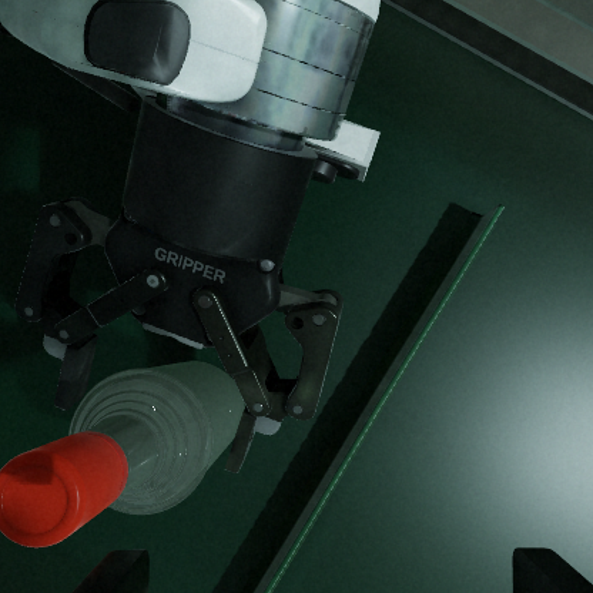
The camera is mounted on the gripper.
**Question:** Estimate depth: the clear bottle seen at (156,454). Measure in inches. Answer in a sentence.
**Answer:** The clear bottle seen at (156,454) sits 9.8 inches from the camera.

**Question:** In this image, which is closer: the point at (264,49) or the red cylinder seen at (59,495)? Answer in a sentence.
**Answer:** Between the point at (264,49) and the red cylinder seen at (59,495), the one closer to the camera is the red cylinder seen at (59,495).

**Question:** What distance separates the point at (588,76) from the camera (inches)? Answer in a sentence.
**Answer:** Relative to the camera, the point at (588,76) sits at a depth of 15.3 inches.

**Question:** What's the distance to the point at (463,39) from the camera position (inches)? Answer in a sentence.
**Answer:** The distance from the camera to the point at (463,39) is 16.6 inches.

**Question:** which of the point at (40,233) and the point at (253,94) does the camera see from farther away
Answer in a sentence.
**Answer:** Depth comparison of the point at (40,233) and the point at (253,94): the farther is the point at (40,233).

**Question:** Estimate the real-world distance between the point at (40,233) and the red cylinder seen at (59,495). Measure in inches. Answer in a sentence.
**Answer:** The point at (40,233) and the red cylinder seen at (59,495) are 5.3 inches apart.

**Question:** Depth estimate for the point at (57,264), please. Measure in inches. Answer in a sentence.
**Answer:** Along the camera's viewing axis, the point at (57,264) is 10.9 inches out.

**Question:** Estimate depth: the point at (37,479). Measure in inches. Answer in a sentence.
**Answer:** From the lens, the point at (37,479) is about 6.9 inches away.

